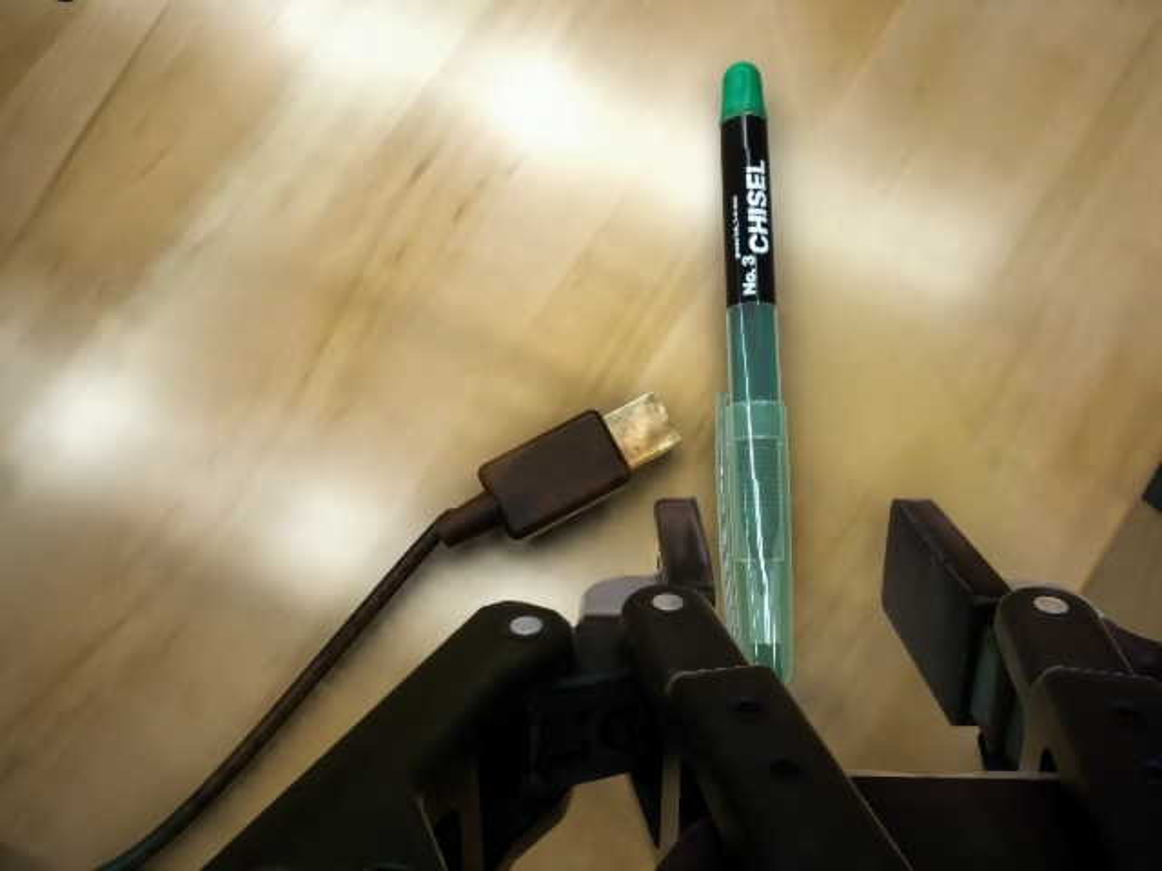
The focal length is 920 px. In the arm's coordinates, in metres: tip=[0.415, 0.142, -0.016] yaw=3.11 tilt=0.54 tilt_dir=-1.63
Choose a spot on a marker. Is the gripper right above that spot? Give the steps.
Marker: pixel (741, 115)
Going straight down, the gripper lands at: (774, 546)
Gap right in the picture ≈ -0.004 m
Gap up in the picture ≈ 0.093 m
Picture right, in the arm's axes = (cos(yaw), sin(yaw)) = (cos(3.11), sin(3.11)) = (-1.000, 0.032)
Picture up, in the arm's axes = (-sin(yaw), cos(yaw)) = (-0.032, -1.000)
Move = gap right · picture right + gap up · picture up = -0.004 · (-1.000, 0.032) + 0.093 · (-0.032, -1.000) = (0.001, -0.093) m
Target = tip + move = (0.415, 0.142) + (0.001, -0.093) = (0.416, 0.049) m
Distance to move = √(0.001² + (-0.093)²) = 0.093 m
Lined up (within 0.02 m)? 0.093 ≥ 0.02, so no
